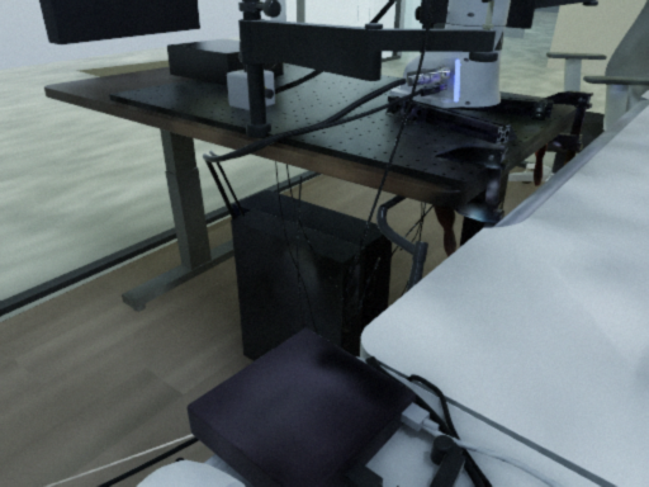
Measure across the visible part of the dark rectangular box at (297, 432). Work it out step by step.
Physical size ≈ 13.0 cm
Edges: (248, 483), (366, 362)
Size in the image = √((366 - 248)² + (483 - 362)²) = 169 px
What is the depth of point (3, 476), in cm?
116.6
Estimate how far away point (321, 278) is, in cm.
118.0
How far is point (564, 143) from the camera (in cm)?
116.5
